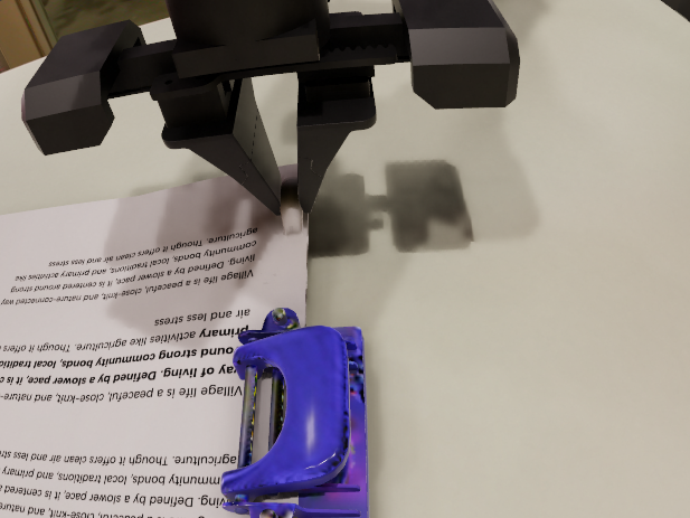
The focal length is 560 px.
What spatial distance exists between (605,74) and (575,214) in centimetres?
16.4

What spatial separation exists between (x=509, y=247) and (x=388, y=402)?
10.4 cm

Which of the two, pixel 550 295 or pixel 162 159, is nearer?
pixel 550 295

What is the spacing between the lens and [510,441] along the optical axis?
210 mm

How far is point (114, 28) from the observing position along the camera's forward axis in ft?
0.667

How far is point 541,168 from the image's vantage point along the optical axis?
0.312 meters

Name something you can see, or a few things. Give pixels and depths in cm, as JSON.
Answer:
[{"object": "blue hole punch", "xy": [332, 486], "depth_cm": 18.3}]

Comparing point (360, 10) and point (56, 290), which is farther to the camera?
point (360, 10)

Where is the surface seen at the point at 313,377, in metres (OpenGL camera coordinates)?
(-0.010, -0.040, -0.185)

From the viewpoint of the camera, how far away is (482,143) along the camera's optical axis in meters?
0.329

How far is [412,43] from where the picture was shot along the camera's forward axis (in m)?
0.176

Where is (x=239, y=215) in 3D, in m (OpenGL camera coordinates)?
(-0.053, 0.023, -0.280)

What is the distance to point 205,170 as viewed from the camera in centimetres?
33.0

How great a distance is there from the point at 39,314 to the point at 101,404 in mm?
74

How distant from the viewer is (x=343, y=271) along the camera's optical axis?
27.2 centimetres

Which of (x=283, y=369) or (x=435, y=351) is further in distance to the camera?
(x=435, y=351)

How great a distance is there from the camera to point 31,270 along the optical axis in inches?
11.05

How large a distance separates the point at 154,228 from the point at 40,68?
11.7 cm
